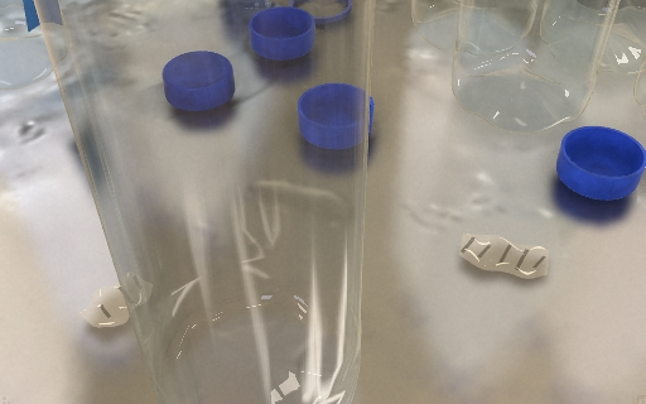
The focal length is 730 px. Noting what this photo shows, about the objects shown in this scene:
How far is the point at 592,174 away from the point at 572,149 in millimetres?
26

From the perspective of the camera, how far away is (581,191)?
25.5 centimetres

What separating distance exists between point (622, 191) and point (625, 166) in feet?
0.06

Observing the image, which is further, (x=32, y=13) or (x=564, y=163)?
(x=32, y=13)

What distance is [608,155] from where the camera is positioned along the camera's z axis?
0.27 meters

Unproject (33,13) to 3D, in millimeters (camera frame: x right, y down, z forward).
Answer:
(-115, -75, 288)

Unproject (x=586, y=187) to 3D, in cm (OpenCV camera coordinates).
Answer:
(9.2, -0.5, 25.3)

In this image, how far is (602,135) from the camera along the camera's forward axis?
26.9 cm

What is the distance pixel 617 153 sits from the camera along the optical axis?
270 millimetres

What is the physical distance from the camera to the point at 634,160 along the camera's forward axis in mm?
263

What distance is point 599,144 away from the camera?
27.2 centimetres

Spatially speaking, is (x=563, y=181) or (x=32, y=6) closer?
(x=563, y=181)

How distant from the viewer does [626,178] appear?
24.7 centimetres

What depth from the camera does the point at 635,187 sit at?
255 millimetres

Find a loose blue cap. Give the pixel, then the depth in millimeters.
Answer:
[583,160], 269 millimeters

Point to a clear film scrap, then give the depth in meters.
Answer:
[528, 263], 0.233 meters
